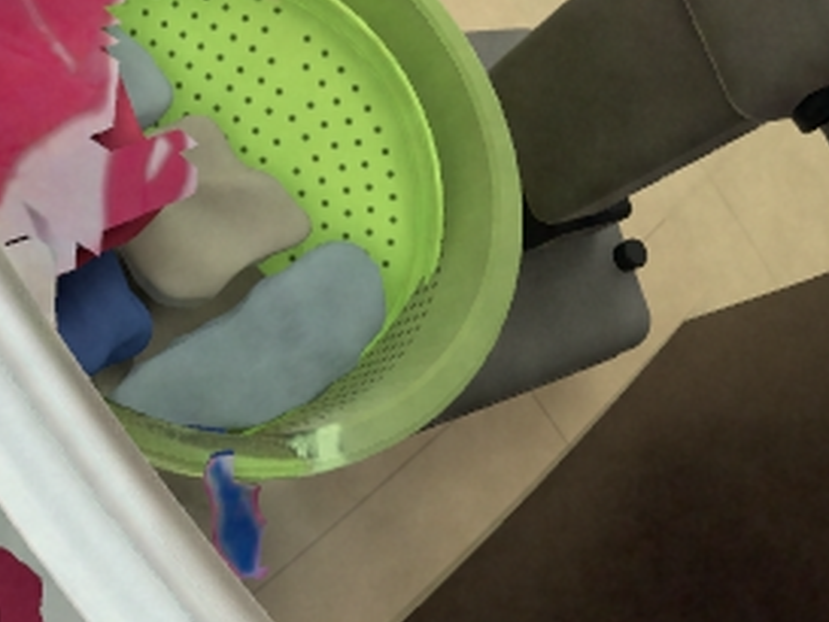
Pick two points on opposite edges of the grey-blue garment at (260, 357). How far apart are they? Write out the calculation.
Physical size: about 8.0 cm
Edge pixels: (228, 309), (295, 409)
Size in pixels = sqrt((295 - 228)^2 + (409 - 309)^2) = 120 px
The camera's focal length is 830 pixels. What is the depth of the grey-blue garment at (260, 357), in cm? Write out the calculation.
Distance from the camera = focal length * physical size / size in pixels = 830 * 8.0 / 120 = 55.3 cm
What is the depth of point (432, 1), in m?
0.570
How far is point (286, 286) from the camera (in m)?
0.559
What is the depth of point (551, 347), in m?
0.976
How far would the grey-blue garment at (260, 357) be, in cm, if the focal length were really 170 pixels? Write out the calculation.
Distance from the camera = focal length * physical size / size in pixels = 170 * 8.0 / 120 = 11.3 cm
